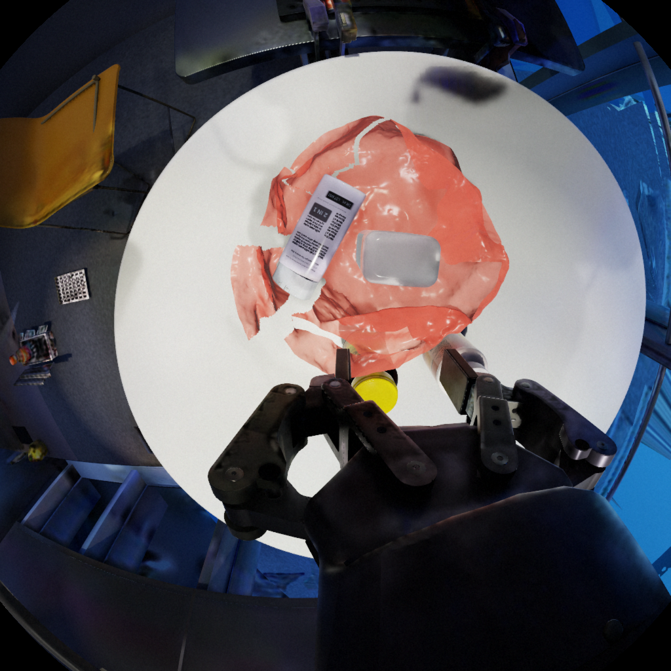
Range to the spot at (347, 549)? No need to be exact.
5 centimetres

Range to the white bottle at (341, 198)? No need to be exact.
24 centimetres

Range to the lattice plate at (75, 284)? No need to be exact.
129 centimetres

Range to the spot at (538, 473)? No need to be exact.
7 centimetres

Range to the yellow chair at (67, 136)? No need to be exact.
48 centimetres

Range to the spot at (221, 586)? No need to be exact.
102 centimetres

